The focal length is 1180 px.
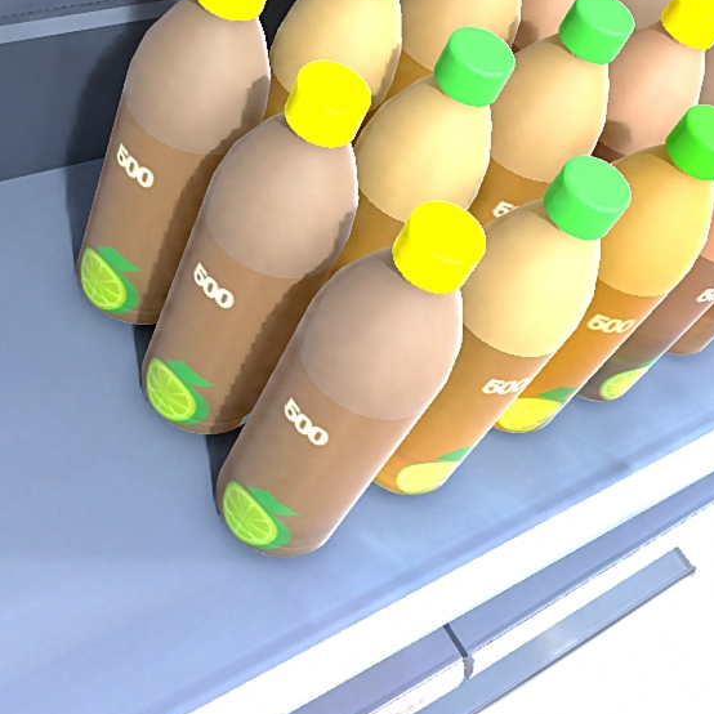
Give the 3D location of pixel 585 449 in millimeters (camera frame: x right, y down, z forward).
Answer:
(130, 52, 679)

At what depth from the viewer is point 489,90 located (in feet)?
1.616

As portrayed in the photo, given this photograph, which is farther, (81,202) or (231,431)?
(81,202)

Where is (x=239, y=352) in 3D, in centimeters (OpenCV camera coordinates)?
(-5.4, -0.2, 53.3)

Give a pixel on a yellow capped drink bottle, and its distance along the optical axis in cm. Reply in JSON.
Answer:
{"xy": [373, 388], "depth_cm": 45.2}

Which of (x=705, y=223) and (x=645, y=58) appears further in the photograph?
(x=645, y=58)

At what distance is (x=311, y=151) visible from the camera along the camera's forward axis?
45.6cm

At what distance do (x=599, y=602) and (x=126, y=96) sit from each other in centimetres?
181.0

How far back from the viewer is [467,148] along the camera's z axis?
51.2 cm

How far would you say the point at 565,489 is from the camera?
65.7 cm

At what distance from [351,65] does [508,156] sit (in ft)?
0.304

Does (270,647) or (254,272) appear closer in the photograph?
(254,272)

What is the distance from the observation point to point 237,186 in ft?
1.544

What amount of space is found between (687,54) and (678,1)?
27mm

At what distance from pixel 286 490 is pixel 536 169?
0.659 ft

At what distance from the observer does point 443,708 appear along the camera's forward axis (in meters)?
1.931

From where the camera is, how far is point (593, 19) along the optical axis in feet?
1.751

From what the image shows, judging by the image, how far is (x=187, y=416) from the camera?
0.578 metres
